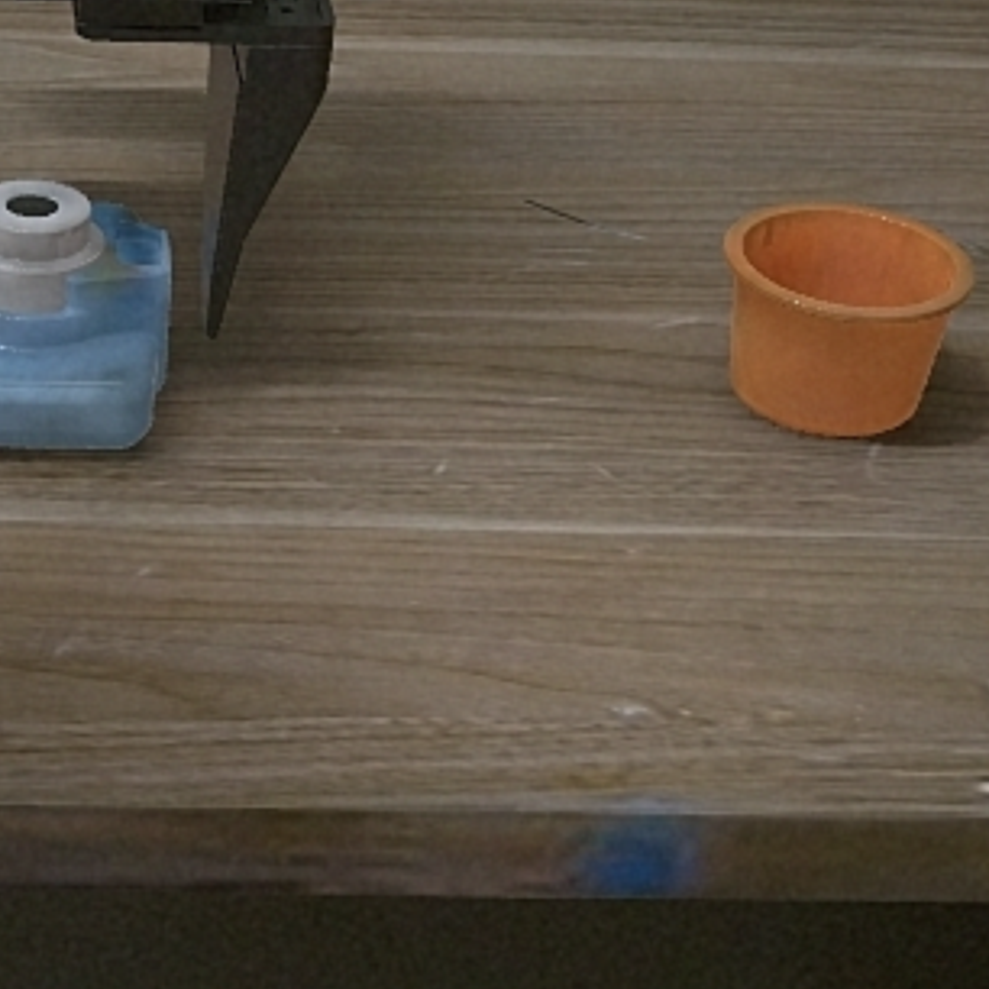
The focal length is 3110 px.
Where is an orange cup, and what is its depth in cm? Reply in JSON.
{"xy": [867, 311], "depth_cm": 75.3}
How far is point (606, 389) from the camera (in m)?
0.796
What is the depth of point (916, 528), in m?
0.748
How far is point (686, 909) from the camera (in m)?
2.034
